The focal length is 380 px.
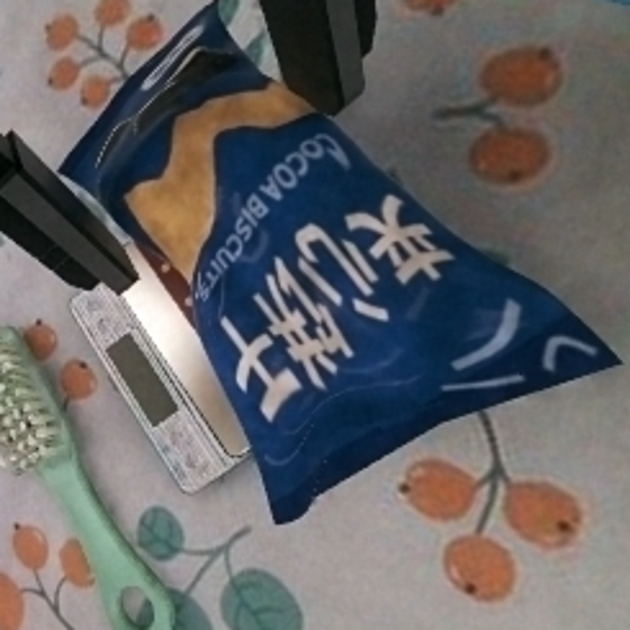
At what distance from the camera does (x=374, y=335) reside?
81 mm

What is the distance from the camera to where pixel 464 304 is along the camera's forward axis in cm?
8.4

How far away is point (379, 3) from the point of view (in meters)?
0.192

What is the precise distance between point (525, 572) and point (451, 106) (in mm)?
169

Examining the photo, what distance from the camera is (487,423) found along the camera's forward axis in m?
0.160

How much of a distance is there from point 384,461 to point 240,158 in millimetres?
122

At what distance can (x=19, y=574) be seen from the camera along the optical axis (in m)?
0.130

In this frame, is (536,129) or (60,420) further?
(536,129)

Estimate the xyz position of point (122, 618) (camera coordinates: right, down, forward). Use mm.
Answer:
(-81, 130, 129)

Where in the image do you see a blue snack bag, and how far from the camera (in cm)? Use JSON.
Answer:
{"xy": [394, 327], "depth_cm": 8.2}

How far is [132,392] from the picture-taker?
0.144 meters

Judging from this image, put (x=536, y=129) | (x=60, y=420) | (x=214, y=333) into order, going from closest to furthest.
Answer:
(x=214, y=333), (x=60, y=420), (x=536, y=129)

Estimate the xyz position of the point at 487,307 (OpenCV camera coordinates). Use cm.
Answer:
(2.6, 0.1, 8.4)

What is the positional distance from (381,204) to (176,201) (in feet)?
0.130

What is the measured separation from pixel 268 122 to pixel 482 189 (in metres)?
0.113

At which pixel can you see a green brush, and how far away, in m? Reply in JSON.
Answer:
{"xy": [27, 425], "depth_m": 0.127}

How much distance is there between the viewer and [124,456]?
0.482 feet

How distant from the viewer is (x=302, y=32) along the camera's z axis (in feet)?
0.289
